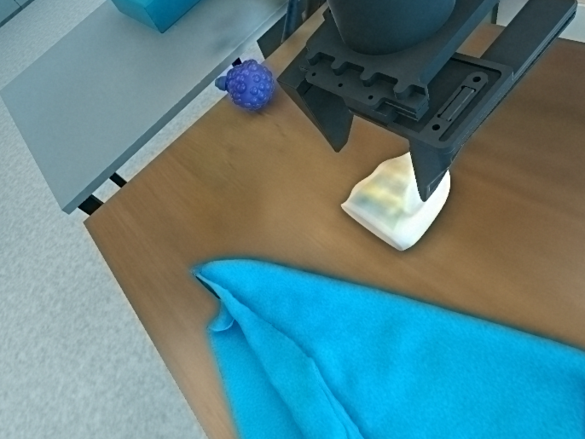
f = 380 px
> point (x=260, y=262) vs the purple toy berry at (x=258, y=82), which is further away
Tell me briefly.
The purple toy berry at (x=258, y=82).
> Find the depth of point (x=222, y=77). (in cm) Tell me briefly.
That's 40.4 cm.
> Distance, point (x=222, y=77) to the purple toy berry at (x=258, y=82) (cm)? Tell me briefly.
Somewhere around 4.3 cm.
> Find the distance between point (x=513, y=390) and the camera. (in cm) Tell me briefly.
Somewhere near 24.8 cm.
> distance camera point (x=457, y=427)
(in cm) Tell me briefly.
The camera is 24.6 cm from point (x=457, y=427).
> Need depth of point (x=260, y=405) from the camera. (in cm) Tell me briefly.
Maybe 28.3 cm.
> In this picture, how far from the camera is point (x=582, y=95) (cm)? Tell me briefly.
32.5 cm, roughly.
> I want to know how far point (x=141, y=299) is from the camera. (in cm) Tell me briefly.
About 35.6 cm.
